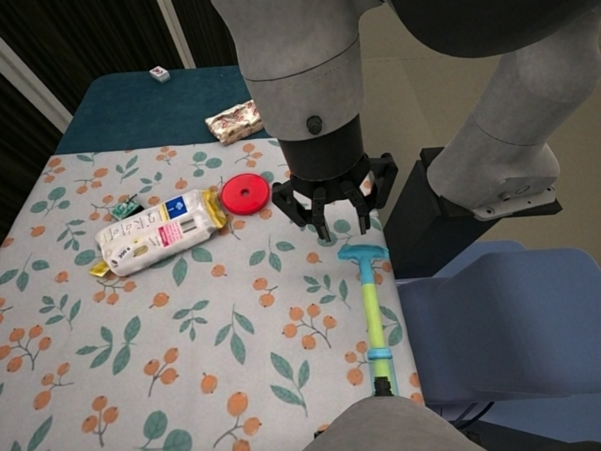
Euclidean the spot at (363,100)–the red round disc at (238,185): 371 mm.
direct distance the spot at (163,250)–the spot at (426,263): 641 mm.
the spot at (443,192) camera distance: 490 mm.
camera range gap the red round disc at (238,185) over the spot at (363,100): 328 mm.
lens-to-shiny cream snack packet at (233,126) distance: 591 mm.
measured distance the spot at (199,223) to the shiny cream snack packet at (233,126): 253 mm.
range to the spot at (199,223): 466 mm.
